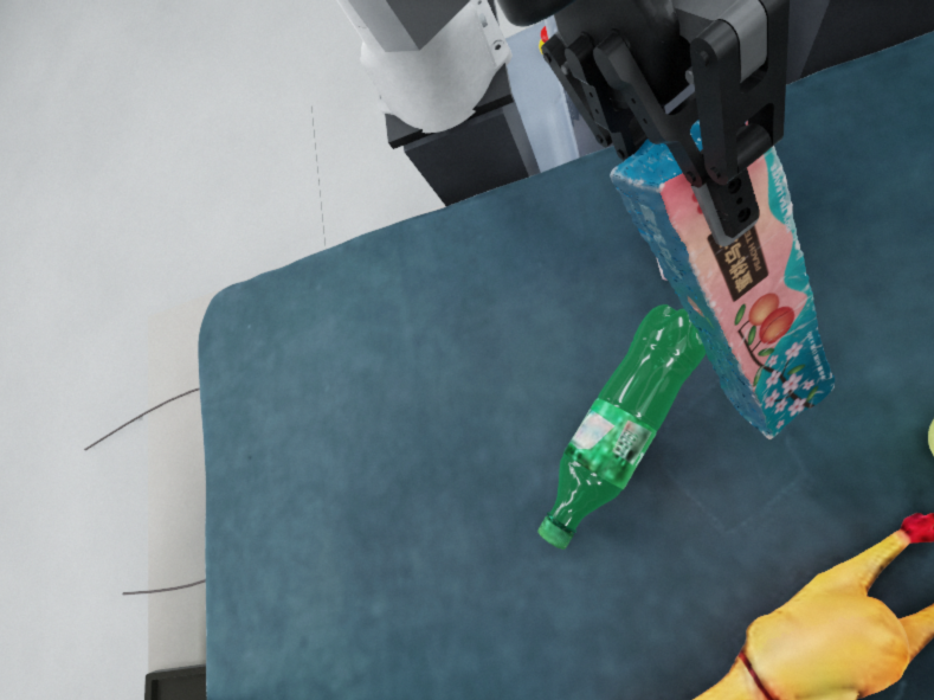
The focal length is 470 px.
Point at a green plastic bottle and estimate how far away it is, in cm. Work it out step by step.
Pixel: (594, 480)
Endpoints: (594, 402), (653, 438)
Apparent size = sqrt((653 - 594)^2 + (438 - 402)^2) = 69 px
True size ≈ 6.1 cm
Distance = focal length * true size / apparent size = 470 * 6.1 / 69 = 41.6 cm
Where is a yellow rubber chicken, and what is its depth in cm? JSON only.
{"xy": [863, 657], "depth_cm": 33.0}
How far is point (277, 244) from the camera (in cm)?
167.9
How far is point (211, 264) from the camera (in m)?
1.772
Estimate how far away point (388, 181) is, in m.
1.563
